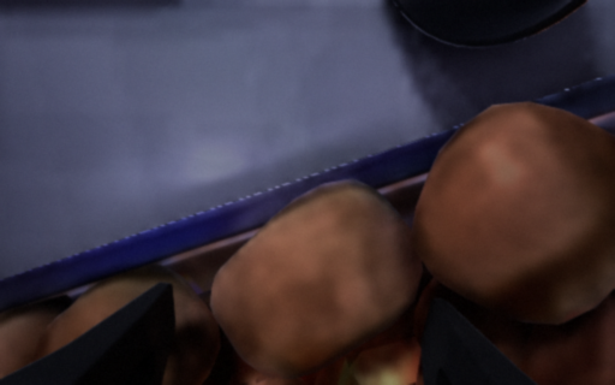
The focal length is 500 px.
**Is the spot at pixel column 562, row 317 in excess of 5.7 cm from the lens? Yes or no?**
Yes

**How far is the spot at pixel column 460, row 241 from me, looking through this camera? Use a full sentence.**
Along the camera's viewing axis, the spot at pixel column 460, row 241 is 9.9 cm out.

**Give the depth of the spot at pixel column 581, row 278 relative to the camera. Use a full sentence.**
The z-distance from the camera to the spot at pixel column 581, row 278 is 9.9 cm.

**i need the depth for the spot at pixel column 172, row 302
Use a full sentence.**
In camera coordinates, the spot at pixel column 172, row 302 has a depth of 11.4 cm.

